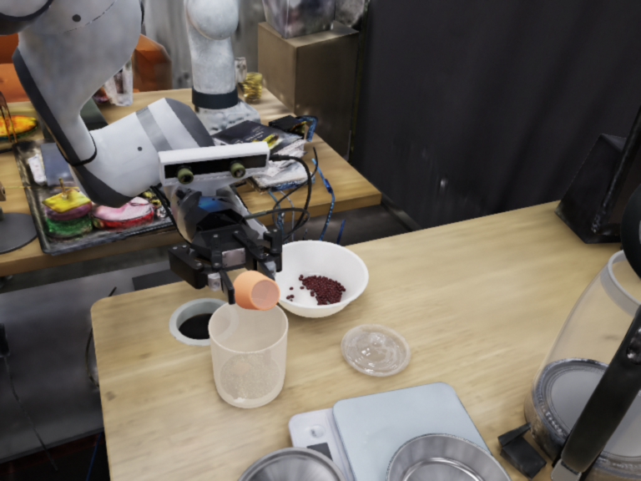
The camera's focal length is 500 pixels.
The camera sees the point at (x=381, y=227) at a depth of 2330 mm.
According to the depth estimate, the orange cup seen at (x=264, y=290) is 480 mm from the camera.
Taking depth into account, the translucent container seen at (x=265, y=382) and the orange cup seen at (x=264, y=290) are 139 mm apart.
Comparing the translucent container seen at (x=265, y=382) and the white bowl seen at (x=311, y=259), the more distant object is the white bowl.
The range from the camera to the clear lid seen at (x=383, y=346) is 641 mm.
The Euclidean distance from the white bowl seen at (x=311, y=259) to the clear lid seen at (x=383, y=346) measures 205 mm.
